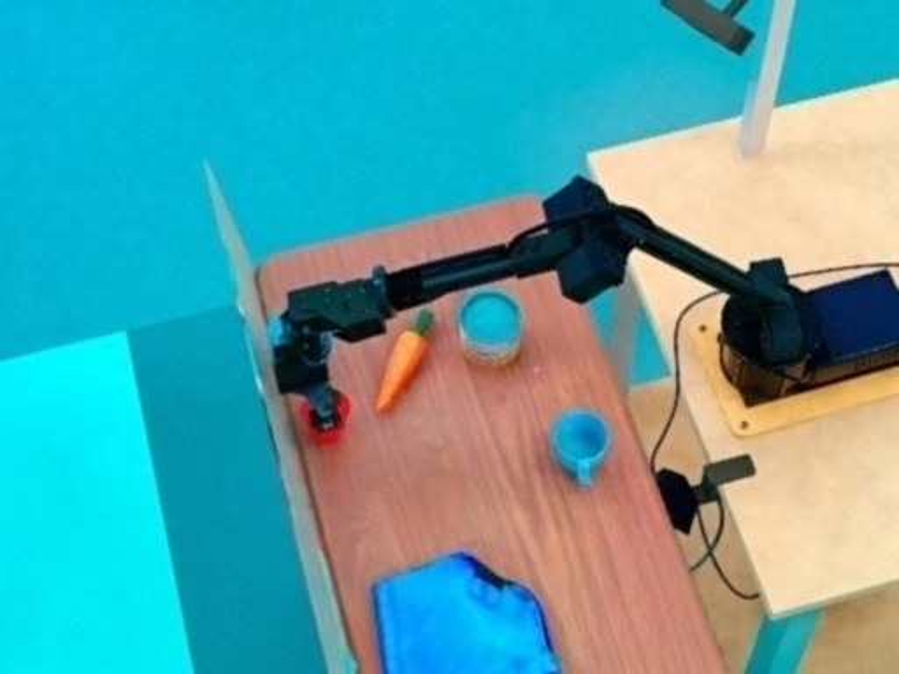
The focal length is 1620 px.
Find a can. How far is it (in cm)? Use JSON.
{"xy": [469, 346], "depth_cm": 167.2}
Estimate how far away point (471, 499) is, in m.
1.62
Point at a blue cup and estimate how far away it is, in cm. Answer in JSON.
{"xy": [583, 432], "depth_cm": 164.0}
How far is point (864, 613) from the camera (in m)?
2.13
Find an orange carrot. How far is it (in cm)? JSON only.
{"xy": [406, 348], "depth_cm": 167.9}
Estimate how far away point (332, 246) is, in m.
1.78
